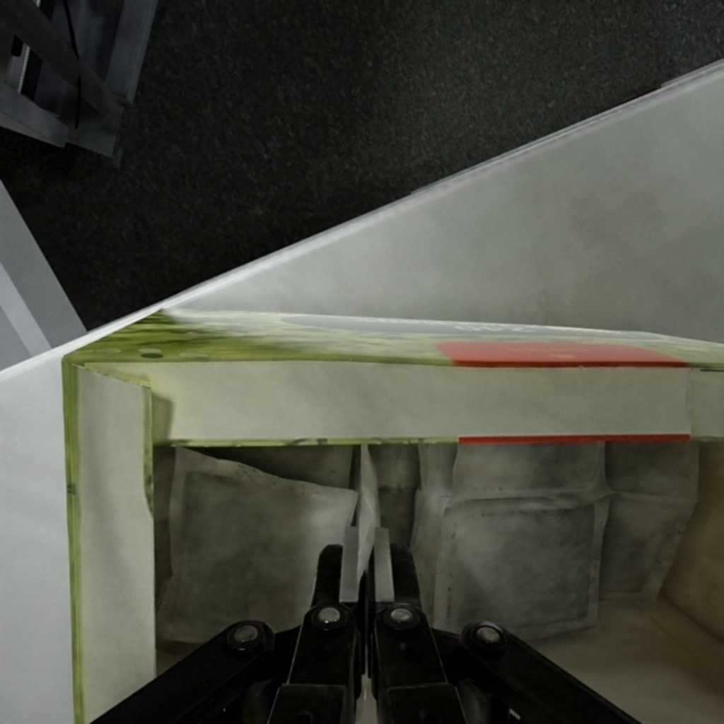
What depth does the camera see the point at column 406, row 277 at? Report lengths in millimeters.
242

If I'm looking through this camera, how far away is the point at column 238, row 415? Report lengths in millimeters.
115

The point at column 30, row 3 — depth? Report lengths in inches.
21.3

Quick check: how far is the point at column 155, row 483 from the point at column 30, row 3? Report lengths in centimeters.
63.1

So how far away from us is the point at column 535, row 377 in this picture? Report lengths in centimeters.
13.1

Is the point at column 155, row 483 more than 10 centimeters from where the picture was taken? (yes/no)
yes

